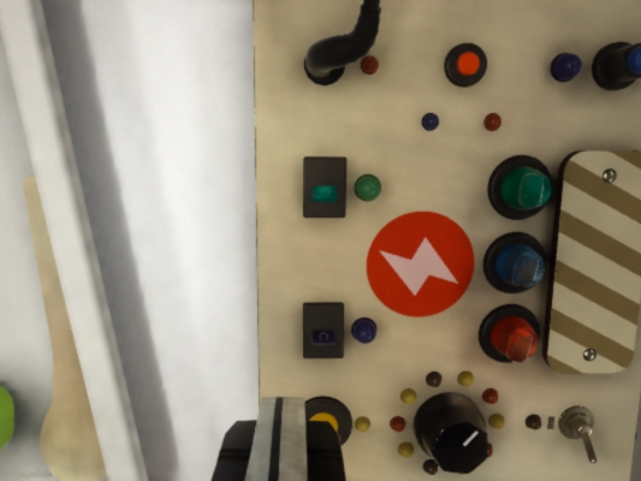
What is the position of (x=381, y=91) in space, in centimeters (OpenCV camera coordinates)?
(2.1, -5.2, 18.1)

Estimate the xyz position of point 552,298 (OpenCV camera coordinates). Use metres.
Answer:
(0.085, 0.021, 0.192)

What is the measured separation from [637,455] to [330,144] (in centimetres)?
118.8

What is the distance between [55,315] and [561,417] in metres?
0.21

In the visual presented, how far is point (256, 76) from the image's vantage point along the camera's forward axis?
178 millimetres

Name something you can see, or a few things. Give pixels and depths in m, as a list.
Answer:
- black cable (338,53): 0.154 m

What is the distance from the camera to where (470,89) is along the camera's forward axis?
0.18m

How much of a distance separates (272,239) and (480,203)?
0.08 meters

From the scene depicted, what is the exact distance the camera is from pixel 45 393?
0.717 ft

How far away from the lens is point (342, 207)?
184 millimetres

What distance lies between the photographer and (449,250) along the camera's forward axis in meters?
0.19

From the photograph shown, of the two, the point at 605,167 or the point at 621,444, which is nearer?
the point at 605,167

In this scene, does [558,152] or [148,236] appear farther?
[148,236]

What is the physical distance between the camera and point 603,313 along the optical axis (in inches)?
7.65

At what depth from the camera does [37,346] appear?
0.21 meters

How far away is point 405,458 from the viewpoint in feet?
0.68

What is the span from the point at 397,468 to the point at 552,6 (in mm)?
179
